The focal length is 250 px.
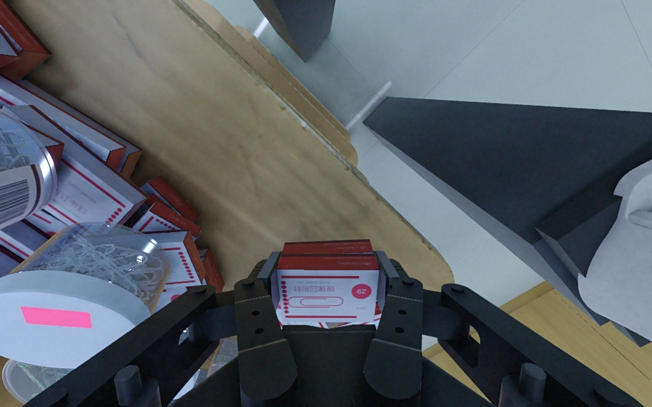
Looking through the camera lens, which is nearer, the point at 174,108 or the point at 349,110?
the point at 174,108

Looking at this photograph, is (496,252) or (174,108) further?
(496,252)

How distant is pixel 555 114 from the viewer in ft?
0.925

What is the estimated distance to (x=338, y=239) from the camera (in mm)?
200

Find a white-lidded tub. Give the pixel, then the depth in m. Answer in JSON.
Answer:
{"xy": [69, 248], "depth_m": 0.108}

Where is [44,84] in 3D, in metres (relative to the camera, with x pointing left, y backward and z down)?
(0.169, -0.151, -0.072)

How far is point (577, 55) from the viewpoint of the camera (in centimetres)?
95.3

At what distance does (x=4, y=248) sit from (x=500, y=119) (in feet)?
1.611

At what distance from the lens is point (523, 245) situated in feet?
0.804

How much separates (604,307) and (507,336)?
207 mm

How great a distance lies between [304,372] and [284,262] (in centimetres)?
7.1

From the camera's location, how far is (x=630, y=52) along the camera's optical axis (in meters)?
0.946

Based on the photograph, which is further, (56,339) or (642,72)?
(642,72)

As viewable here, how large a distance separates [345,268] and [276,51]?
105.5 cm

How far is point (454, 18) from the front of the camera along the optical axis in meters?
0.909

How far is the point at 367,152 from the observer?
112.1 cm

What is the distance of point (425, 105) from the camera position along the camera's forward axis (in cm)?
61.6

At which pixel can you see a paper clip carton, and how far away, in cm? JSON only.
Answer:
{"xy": [367, 248], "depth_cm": 14.4}

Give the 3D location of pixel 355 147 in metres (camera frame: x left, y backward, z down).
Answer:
(-0.131, -1.111, -0.250)

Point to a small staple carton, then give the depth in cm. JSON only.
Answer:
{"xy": [158, 220], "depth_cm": 14.3}
